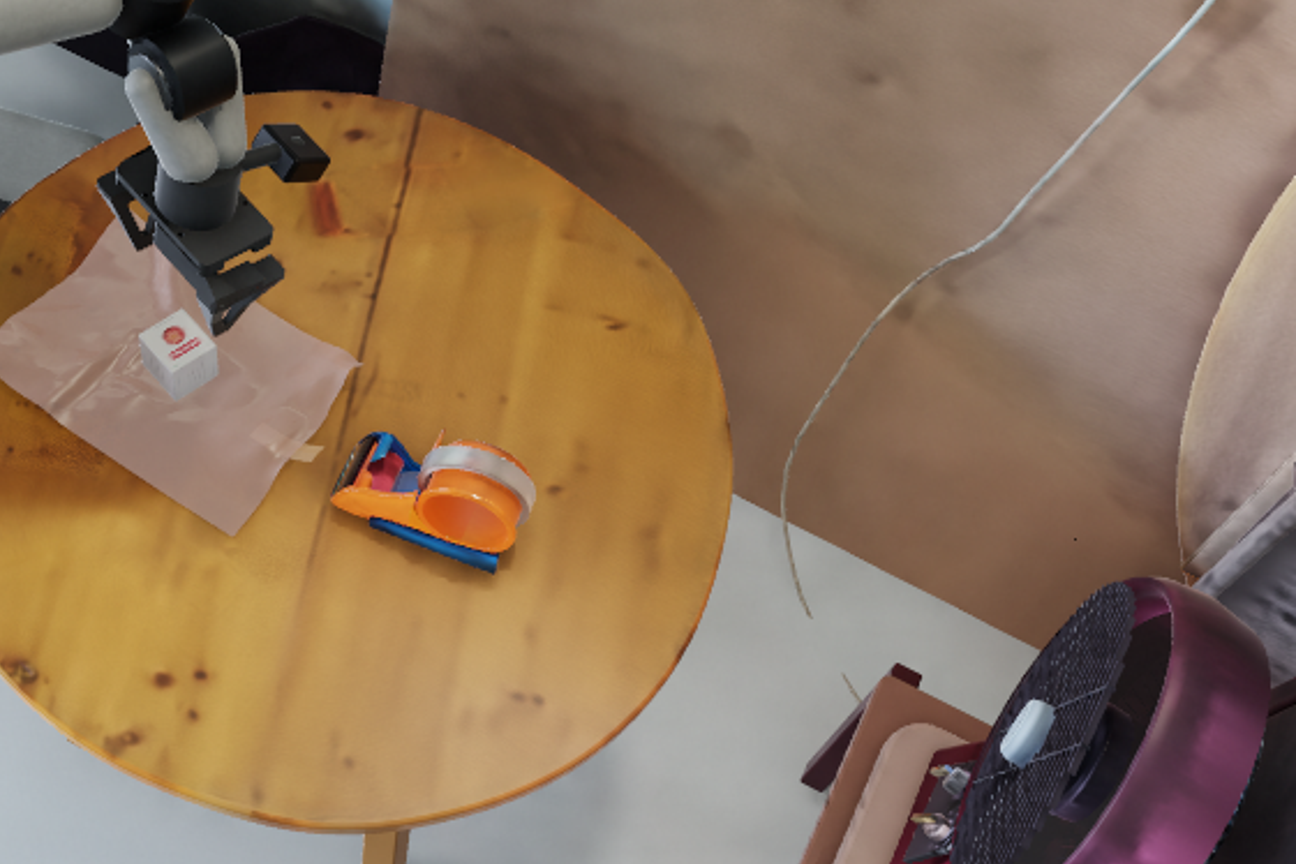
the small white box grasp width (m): 0.05
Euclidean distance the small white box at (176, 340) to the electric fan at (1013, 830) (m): 0.74
